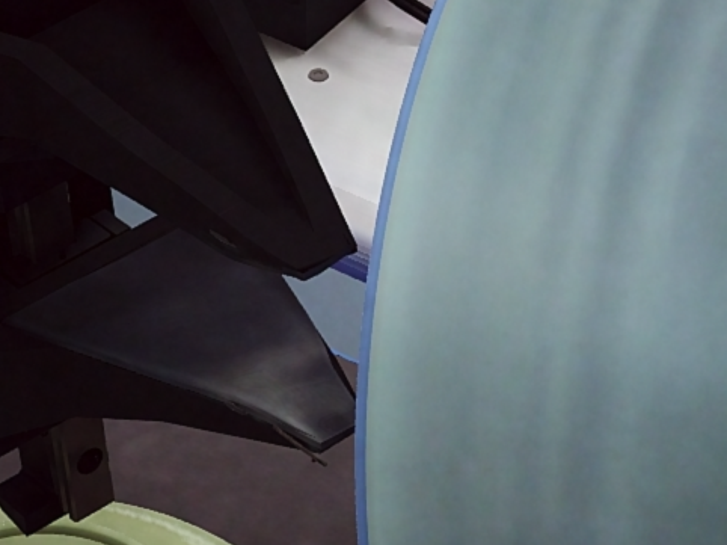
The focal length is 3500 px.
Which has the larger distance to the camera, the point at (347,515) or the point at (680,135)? the point at (347,515)
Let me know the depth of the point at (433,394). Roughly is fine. roughly 41 cm
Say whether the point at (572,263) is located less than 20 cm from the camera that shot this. no
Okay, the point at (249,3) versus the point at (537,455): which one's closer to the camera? the point at (537,455)
